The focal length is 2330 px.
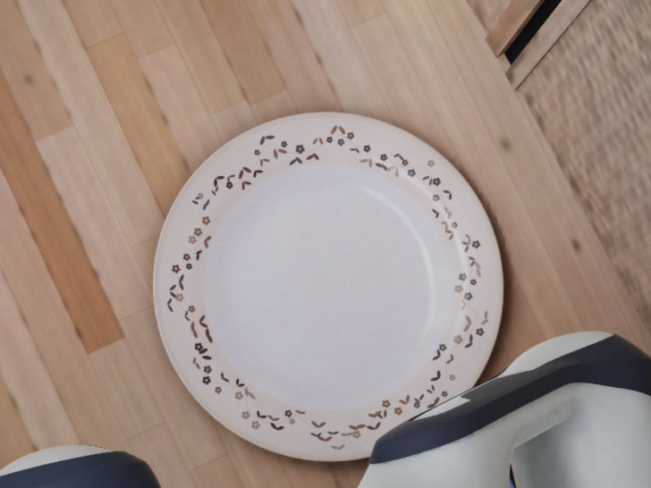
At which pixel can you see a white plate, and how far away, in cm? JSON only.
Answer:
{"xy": [326, 333], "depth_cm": 180.5}

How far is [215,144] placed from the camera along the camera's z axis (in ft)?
5.983

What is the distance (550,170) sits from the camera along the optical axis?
184.6cm

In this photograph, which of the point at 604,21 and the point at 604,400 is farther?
the point at 604,21

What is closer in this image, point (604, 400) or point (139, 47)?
point (604, 400)

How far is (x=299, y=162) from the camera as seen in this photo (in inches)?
71.35

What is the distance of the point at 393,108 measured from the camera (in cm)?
184.1

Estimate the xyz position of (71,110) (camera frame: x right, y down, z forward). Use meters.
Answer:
(-0.198, -0.104, 1.817)

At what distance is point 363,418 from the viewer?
1785 millimetres

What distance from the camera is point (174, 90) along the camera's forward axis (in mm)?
1827

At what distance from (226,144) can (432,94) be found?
17.3 centimetres

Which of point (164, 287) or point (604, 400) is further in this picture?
point (164, 287)

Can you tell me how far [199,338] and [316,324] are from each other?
0.092 m

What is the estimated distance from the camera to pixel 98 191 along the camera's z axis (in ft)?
5.937

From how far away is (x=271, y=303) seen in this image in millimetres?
1804

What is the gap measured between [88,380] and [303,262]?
0.622ft

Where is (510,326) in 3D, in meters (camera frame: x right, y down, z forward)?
(0.145, 0.065, 1.825)

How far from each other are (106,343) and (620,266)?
0.402m
